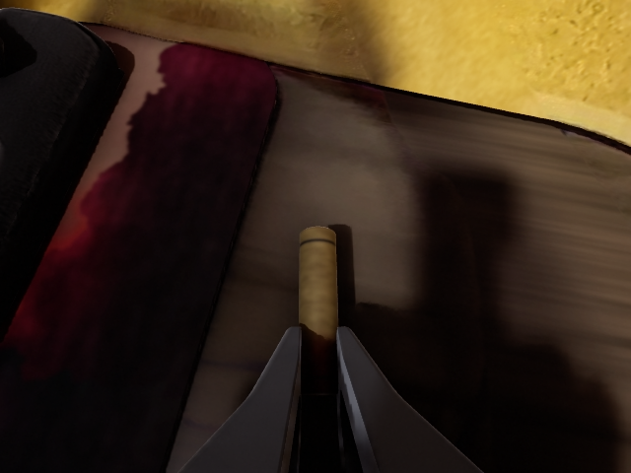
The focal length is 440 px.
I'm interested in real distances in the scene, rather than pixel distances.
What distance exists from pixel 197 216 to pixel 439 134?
3.65 inches

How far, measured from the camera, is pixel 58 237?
14.2 cm

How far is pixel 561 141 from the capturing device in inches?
6.43

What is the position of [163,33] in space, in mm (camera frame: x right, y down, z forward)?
(-60, -80, 172)

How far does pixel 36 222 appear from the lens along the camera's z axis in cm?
13.5

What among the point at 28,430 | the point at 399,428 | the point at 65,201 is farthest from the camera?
the point at 65,201

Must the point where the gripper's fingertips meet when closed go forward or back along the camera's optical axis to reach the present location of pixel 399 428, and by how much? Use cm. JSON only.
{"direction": "back", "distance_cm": 4.6}

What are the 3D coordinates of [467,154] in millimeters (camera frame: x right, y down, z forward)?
(56, -30, 160)

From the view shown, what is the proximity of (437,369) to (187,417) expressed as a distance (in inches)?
2.93

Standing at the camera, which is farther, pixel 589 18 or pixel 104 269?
pixel 589 18

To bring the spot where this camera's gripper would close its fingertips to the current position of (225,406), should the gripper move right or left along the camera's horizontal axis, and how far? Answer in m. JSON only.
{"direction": "left", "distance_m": 0.027}

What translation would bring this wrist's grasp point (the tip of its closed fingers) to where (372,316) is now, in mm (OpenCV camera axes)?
(17, -3, 25)

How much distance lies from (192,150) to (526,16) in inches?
5.20

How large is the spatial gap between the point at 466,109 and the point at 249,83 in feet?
0.275

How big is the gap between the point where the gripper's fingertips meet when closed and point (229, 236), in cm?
5.1

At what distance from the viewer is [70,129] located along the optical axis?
5.62 inches

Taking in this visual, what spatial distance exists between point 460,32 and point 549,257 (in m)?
0.088

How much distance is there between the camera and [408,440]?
62mm

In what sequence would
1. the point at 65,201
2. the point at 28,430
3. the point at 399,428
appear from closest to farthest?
the point at 399,428 → the point at 28,430 → the point at 65,201

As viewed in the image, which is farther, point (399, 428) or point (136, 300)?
point (136, 300)

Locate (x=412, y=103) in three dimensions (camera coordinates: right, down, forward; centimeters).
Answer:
(3.7, -5.1, 16.8)

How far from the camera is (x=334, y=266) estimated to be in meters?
0.117

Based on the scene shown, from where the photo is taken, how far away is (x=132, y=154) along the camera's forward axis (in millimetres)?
154

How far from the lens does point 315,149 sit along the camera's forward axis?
160 millimetres

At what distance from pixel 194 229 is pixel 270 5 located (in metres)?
0.091

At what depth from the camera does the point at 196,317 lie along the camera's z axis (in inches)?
5.23
